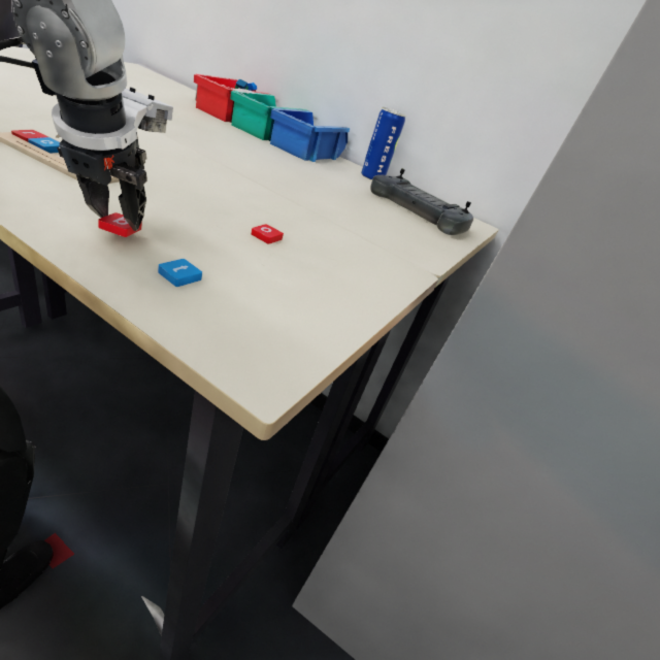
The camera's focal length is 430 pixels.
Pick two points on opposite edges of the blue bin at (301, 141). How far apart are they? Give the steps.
Real size ≈ 18.3 cm
Edge pixels: (274, 121), (343, 151)
Apparent size = √((343 - 274)² + (151 - 121)²) = 75 px
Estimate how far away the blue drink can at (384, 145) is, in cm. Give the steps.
Real size ≈ 5.9 cm
Edge pixels: (370, 140), (395, 149)
Apparent size = √((395 - 370)² + (149 - 140)²) = 27 px
Distance = focal length × real size / apparent size = 430 × 5.9 / 27 = 94.0 cm
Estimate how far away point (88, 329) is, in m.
1.435
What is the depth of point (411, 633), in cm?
75.3
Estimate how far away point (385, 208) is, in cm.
81.9
